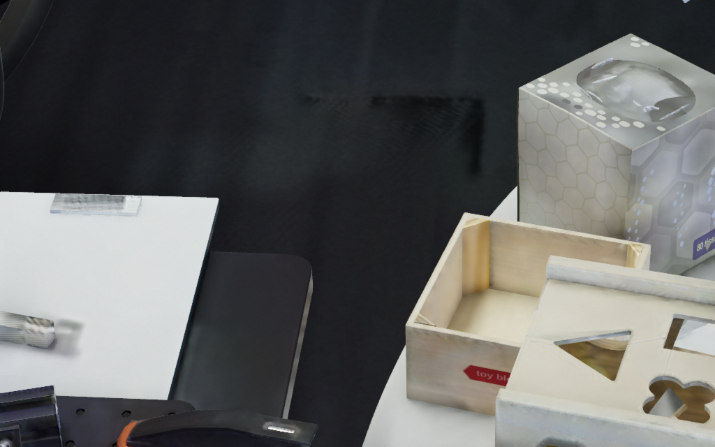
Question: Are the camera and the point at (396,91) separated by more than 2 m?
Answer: yep

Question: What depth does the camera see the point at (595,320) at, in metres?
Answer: 1.20

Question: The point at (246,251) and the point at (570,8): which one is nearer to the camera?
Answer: point at (246,251)

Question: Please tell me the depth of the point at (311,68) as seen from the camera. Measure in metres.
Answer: 3.13

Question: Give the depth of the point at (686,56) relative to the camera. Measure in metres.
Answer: 3.13

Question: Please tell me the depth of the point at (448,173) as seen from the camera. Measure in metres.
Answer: 2.89

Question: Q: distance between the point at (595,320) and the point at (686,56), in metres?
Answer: 1.99

